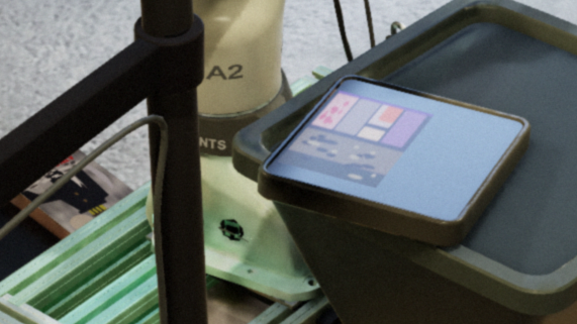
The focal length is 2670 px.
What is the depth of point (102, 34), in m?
4.07
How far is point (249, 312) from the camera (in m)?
2.40
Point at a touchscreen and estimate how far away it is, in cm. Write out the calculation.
Position in the image: (389, 184)
Endpoints: (291, 130), (501, 187)
Size in pixels = sqrt((501 - 291)^2 + (187 - 130)^2) = 218 px
Actual size ≈ 17.7 cm
Distance = focal length * actual size / size in pixels = 2670 * 17.7 / 218 = 216.8 cm
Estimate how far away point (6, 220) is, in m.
3.02
